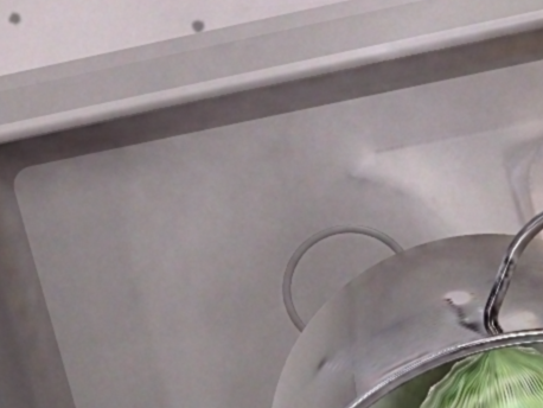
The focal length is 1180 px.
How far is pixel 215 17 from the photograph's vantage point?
277mm

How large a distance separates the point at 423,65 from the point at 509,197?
0.048m

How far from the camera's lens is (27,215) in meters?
0.358

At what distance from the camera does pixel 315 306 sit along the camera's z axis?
0.362 metres

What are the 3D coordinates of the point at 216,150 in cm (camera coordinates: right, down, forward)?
(-1.6, -1.6, 35.0)

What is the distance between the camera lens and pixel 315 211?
1.162 ft

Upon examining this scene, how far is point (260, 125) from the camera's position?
0.348 meters

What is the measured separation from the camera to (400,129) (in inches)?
13.66

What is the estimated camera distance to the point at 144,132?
349mm

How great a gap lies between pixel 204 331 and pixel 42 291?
5.1 centimetres

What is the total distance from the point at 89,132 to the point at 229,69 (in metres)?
0.082

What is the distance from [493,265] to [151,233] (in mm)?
164

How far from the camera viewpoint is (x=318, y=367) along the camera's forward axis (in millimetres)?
210

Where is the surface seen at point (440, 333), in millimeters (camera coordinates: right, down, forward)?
(27, 21, 187)

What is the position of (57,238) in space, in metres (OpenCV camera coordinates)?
(-0.065, 0.011, 0.359)

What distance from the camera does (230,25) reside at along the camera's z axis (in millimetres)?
278
